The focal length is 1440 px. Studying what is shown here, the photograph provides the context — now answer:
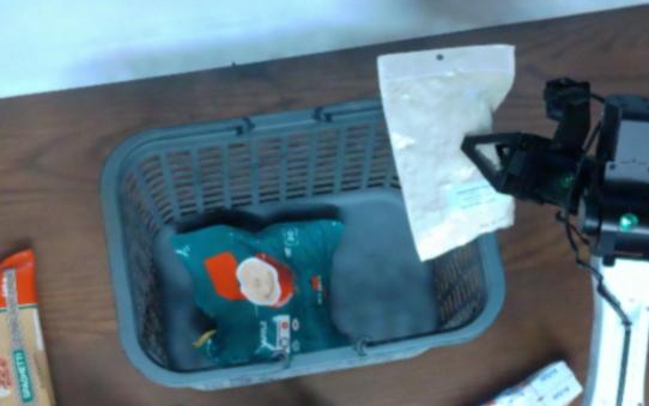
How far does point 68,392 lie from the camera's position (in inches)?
72.51

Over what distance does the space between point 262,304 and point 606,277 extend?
0.535 meters

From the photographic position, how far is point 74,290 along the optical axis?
1.883m

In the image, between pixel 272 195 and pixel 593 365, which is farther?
pixel 272 195

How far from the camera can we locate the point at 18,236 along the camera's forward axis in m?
1.902

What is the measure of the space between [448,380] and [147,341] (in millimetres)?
425

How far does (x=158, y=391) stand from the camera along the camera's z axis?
1.848 metres

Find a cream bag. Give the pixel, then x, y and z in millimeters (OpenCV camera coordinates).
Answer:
(463, 104), at (152, -107, 1573)

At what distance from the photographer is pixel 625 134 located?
1.392 metres

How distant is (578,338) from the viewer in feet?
6.225

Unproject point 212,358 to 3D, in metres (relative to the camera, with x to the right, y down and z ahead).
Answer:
(-0.138, 0.192, 1.783)

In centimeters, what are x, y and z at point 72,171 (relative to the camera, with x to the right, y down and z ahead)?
(-33.7, -4.2, 193.3)

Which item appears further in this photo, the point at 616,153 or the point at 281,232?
the point at 281,232

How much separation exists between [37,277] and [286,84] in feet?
1.400

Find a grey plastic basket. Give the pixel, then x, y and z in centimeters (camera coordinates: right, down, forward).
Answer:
[406,302], at (10.7, 12.9, 187.2)

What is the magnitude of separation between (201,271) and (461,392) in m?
0.372

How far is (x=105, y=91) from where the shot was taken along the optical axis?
197.1cm

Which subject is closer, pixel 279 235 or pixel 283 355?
pixel 283 355

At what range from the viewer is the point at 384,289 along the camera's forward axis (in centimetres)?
187.6
